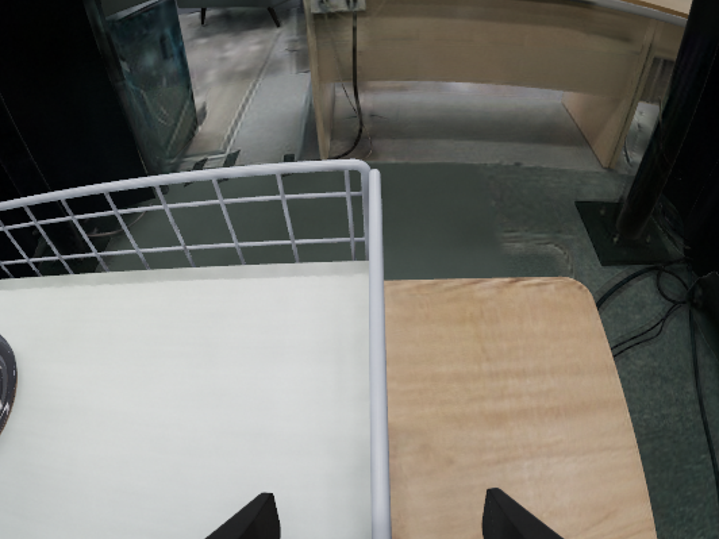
> How far is the spot at pixel (273, 265) located from the spot at pixel (376, 249) in mm? Reply in plain English.
Between the spot at pixel (273, 265) and the spot at pixel (376, 249), the distance is 78 millimetres.
> How far is the spot at pixel (84, 301) located from the spot at pixel (406, 520) in mm? Reply in plain English.
Between the spot at pixel (84, 301) and the spot at pixel (406, 520), the distance is 265 millimetres.
> How far is the spot at pixel (95, 524) located from the spot at pixel (243, 523) in mm? Reply in plain English.
Between the spot at pixel (95, 524) and the spot at pixel (243, 523), the distance is 91 millimetres.
> Depth estimate for the spot at pixel (243, 523), please. [mm] Reply in plain English.
By my estimate, the spot at pixel (243, 523) is 78 millimetres from the camera.
> Is the gap between the camera and the spot at pixel (376, 249) smaller than 52 millimetres?
No.
